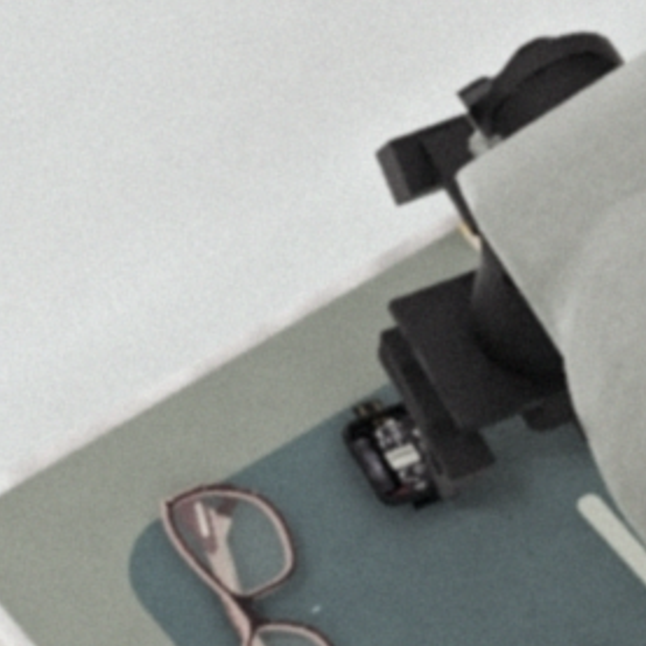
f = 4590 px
Can you tell how far the surface at (341, 460) is from the camera? I need it in metres. Round it.
1.9 metres
How far from the camera would you say the surface at (495, 178) is? I need it in metres. Round it.
1.6 metres
If I'm looking through this camera, how far away is the surface at (523, 514)? I need it in metres. Round it.
1.9 metres
